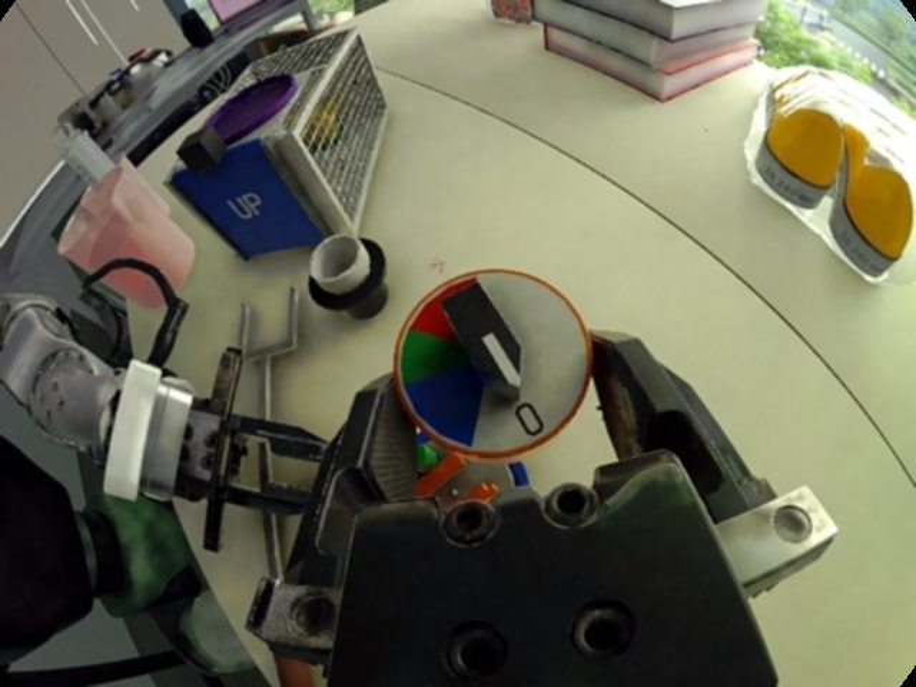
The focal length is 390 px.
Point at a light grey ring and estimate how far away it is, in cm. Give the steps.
Location: (337, 271)
Edge pixels: (320, 284), (362, 243)
Size in pixels = √((362 - 320)² + (284 - 243)²) = 59 px
Physical size ≈ 3.2 cm
Distance from the camera = focal length · physical size / size in pixels = 390 · 3.2 / 59 = 21.2 cm
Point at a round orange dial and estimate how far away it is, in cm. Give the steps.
Location: (468, 377)
Edge pixels: (409, 313), (576, 413)
Size in pixels = √((576 - 409)² + (413 - 313)²) = 195 px
Physical size ≈ 5.0 cm
Distance from the camera = focal length · physical size / size in pixels = 390 · 5.0 / 195 = 10.0 cm
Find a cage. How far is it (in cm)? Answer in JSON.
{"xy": [271, 195], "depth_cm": 21.3}
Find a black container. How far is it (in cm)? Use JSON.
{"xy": [357, 302], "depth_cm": 20.4}
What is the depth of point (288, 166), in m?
0.20
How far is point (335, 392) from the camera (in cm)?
22.2
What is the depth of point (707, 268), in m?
0.21
